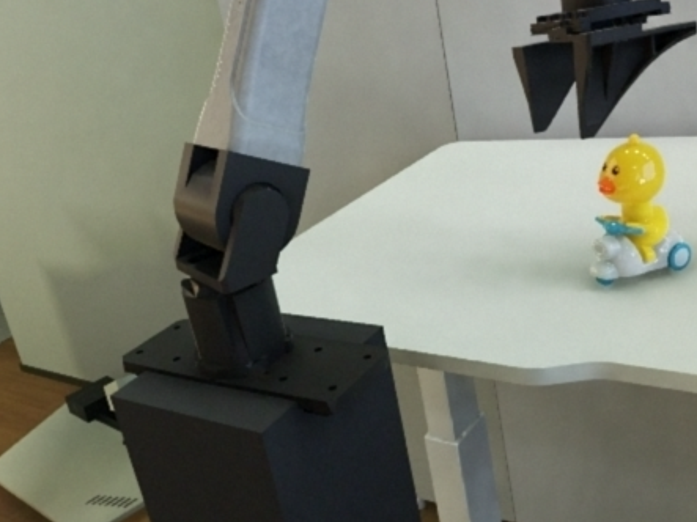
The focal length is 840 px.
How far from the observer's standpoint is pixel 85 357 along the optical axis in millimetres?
2399

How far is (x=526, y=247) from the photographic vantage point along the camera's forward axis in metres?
0.856

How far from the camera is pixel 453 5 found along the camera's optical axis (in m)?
1.208

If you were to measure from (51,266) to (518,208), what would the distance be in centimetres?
168.8

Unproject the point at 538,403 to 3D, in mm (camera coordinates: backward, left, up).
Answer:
(-1419, -316, -236)

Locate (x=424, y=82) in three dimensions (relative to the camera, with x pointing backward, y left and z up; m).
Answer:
(-1.288, -0.115, 0.274)

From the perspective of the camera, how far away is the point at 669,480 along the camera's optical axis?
1.336 m

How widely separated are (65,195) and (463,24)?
1294 millimetres

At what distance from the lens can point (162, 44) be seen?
171.0cm

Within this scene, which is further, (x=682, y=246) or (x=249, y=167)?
(x=682, y=246)

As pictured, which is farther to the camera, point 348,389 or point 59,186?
point 59,186

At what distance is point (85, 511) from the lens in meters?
1.788

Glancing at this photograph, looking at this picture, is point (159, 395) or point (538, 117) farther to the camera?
point (538, 117)

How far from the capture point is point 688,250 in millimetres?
741

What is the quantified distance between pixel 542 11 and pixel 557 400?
62.4cm

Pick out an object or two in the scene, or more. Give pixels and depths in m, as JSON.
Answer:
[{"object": "yellow duck toy", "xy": [637, 184], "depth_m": 0.705}]

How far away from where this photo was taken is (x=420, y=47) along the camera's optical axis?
1.266 m

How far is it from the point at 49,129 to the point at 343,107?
99.3cm
